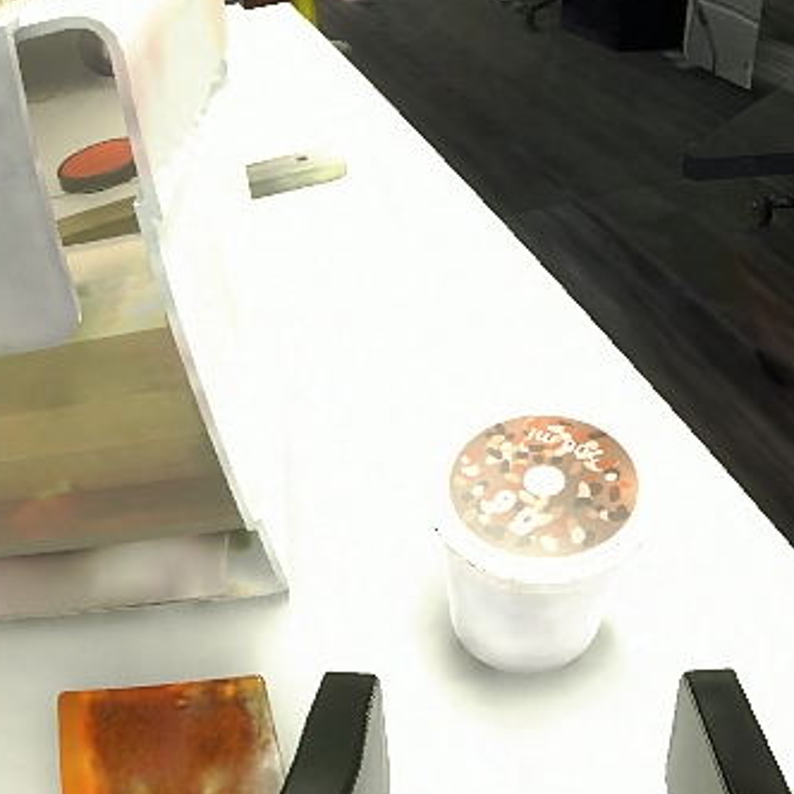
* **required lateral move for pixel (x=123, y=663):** Left.
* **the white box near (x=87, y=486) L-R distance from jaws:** Left by 4.0 in.
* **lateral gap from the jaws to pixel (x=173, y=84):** Left by 2.5 in.
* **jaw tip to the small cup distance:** 2.2 in.
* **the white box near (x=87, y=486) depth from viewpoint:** 5.9 in.
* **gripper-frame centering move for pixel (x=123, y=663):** Left by 3.8 in and down by 1.6 in.
